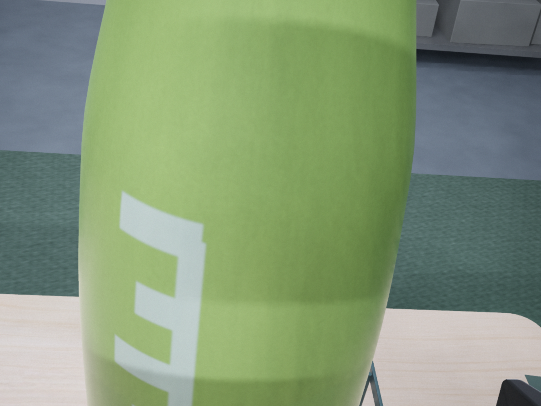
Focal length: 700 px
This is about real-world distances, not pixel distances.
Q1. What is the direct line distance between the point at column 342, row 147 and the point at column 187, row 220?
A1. Roughly 2.7 centimeters.

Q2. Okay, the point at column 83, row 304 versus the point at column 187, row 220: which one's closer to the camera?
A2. The point at column 187, row 220 is nearer.

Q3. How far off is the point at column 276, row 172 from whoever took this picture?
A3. Looks like 10.8 centimeters.

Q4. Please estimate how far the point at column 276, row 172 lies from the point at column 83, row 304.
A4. Somewhere around 6.0 centimeters.

